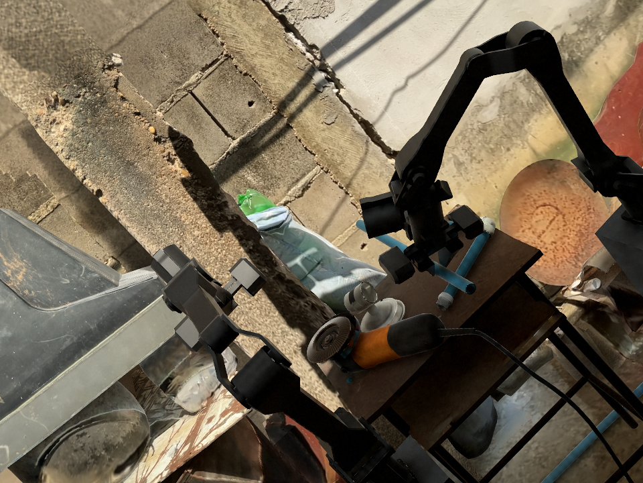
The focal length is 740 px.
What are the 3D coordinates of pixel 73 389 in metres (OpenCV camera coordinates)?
(-0.510, 0.304, 1.538)

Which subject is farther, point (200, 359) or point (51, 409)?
point (200, 359)

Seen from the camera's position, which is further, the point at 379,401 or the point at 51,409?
the point at 51,409

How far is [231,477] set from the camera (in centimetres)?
164.0

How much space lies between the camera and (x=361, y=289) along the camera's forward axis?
1.559m

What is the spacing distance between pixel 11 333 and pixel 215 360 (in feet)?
2.389

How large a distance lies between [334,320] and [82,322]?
1.710 feet

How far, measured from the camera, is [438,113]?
112.7 cm

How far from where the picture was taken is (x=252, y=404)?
974 mm

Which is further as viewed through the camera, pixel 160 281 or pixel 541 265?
pixel 541 265

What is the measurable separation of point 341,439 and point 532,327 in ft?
1.601

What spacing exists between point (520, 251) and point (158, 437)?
35.87 inches

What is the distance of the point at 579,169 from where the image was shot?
1.190m

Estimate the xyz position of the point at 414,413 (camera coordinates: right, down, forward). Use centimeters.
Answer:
(18.5, 34.2, 147.9)

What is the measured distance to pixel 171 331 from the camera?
1585 mm

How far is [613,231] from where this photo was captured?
1.280 meters

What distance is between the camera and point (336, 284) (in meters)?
1.950

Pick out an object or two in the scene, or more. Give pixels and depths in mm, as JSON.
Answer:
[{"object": "long blue pipe", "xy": [456, 278], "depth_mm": 1266}, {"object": "red board", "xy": [641, 79], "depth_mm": 2516}, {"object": "black power cord", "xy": [601, 439], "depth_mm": 1219}]
